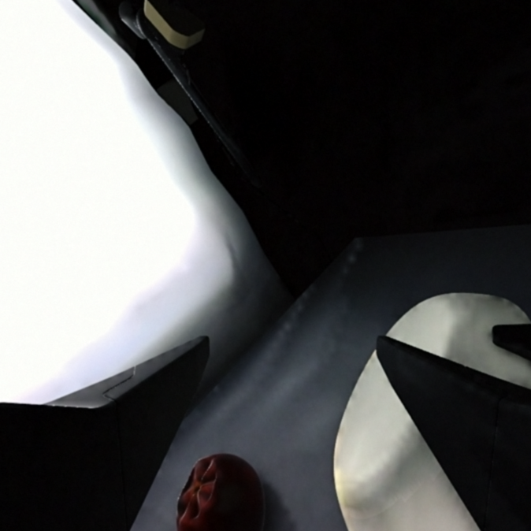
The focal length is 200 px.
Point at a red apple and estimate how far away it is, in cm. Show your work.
Position in the image: (215, 507)
Edges: (177, 505), (264, 505)
Apparent size = 264 - 177 = 87 px
Physical size ~ 7.8 cm
Depth = focal length * physical size / apparent size = 200 * 7.8 / 87 = 17.9 cm
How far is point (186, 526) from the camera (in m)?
0.161
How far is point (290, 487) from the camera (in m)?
0.212
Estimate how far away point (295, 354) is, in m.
0.359
